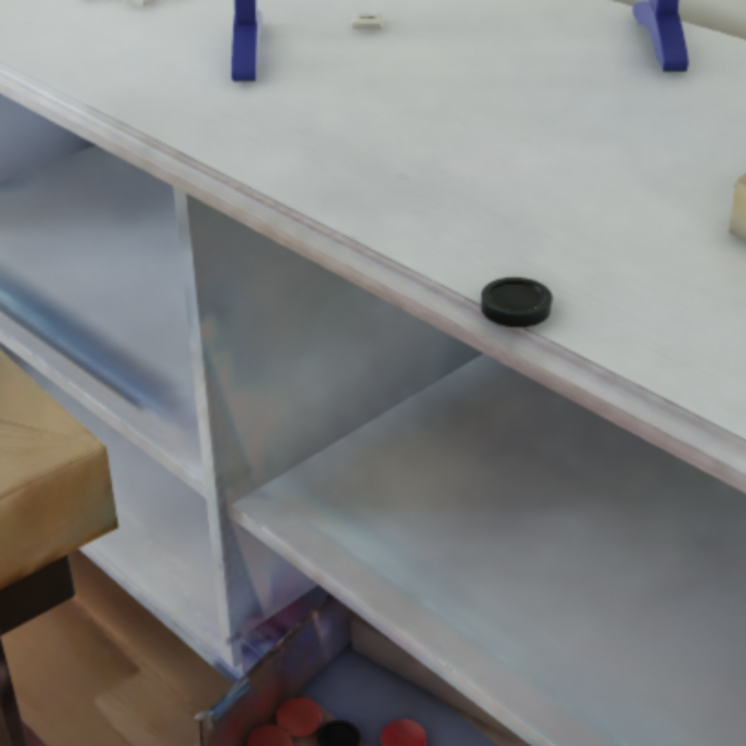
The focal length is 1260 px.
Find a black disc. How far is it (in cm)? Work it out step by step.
Position in the image: (531, 294)
Edge pixels: (481, 302), (553, 302)
Span in the image = 553 − 481 = 72 px
Real span ≈ 3.2 cm
Distance = focal length × real span ÷ span in the image = 1260 × 3.2 ÷ 72 = 56.0 cm
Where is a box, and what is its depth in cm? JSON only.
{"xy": [452, 739], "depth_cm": 92.0}
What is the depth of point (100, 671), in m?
1.228
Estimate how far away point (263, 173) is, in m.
0.685
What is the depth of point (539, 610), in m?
0.843
